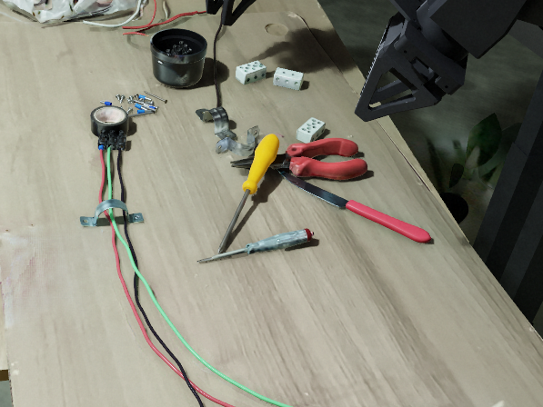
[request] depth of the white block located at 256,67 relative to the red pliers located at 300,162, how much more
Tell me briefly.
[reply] Around 16cm, I think.
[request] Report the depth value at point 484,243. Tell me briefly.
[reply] About 144cm.
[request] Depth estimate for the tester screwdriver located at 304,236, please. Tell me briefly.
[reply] 81cm from the camera.
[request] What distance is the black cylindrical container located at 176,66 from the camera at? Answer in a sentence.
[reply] It's 99cm away.
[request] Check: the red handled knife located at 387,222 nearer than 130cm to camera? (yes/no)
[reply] yes
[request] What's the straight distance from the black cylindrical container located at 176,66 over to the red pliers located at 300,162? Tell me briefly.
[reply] Roughly 22cm in a straight line.
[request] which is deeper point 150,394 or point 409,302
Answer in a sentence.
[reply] Point 409,302 is further away.
